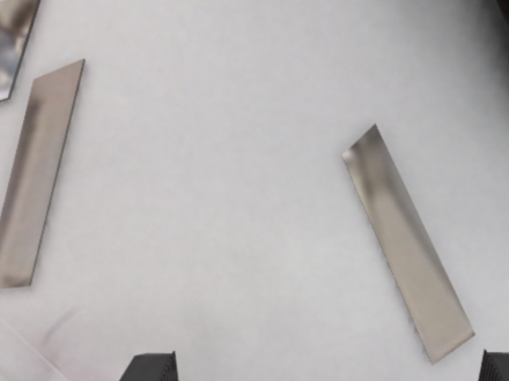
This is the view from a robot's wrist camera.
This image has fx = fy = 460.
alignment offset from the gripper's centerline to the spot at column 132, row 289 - 89mm to the left / 35mm down
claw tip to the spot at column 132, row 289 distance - 136mm
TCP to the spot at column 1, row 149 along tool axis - 116mm
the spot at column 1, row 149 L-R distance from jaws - 146mm to the left
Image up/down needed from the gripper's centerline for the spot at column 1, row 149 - Up
